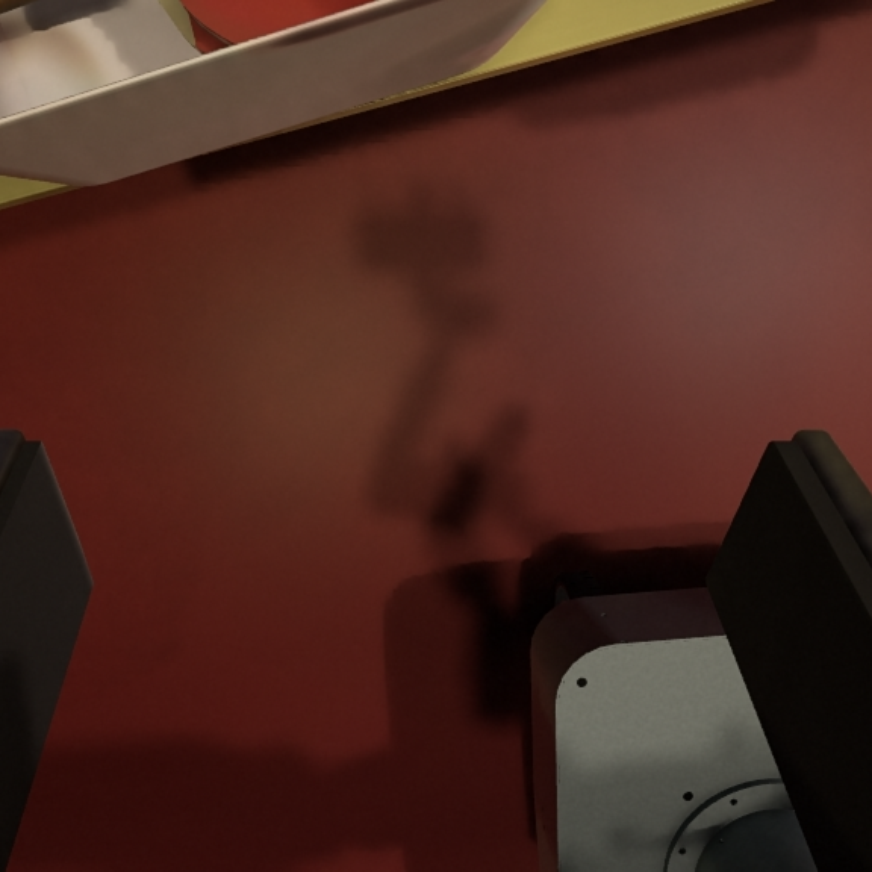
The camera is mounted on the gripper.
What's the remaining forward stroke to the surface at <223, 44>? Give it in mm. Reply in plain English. Ignoring sideways offset, the surface at <223, 44> is ahead of the fingertips along the approach axis by 336 mm.
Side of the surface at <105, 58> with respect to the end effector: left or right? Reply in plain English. For alignment with the surface at <105, 58>, the direction of travel is left.
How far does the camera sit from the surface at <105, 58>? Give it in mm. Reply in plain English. Looking through the camera, the surface at <105, 58> is about 446 mm away.
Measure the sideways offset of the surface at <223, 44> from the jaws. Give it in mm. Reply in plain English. Lining my fingers up with the surface at <223, 44> takes a sideways move of 72 mm left.
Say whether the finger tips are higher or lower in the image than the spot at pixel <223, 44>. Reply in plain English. In the image, the finger tips appear lower than the spot at pixel <223, 44>.
